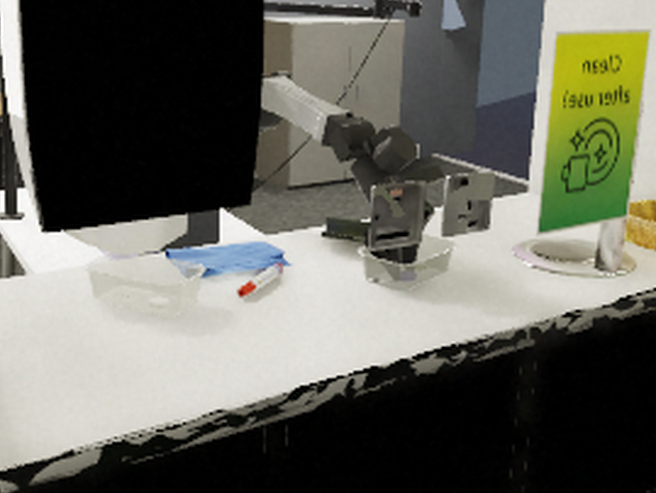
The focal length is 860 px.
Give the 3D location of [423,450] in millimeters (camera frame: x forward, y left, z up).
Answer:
(1254, -133, -287)

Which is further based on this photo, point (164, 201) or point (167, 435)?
point (167, 435)

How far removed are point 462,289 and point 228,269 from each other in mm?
396

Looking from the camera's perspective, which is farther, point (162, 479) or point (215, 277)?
point (215, 277)

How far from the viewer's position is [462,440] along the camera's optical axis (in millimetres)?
1298

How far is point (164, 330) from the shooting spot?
1242 mm

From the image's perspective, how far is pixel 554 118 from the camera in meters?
1.227

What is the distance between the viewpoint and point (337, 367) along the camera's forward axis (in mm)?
1154

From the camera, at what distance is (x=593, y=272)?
1.551 metres

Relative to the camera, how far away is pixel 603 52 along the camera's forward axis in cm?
125.0

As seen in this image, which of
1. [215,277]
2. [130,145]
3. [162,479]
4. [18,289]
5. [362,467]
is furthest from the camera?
[215,277]

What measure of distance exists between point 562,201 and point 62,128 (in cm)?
76.2

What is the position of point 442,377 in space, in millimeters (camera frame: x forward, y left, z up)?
(1236, -160, -182)

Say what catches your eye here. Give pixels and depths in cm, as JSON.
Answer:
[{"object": "clear lunchbox", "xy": [174, 291], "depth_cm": 127.2}, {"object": "wicker basket", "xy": [652, 218], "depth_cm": 181.4}]

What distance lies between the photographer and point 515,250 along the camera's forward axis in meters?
1.651

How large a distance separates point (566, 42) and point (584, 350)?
502mm

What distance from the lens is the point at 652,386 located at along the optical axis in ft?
5.108

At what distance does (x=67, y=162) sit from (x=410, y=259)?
2.535ft
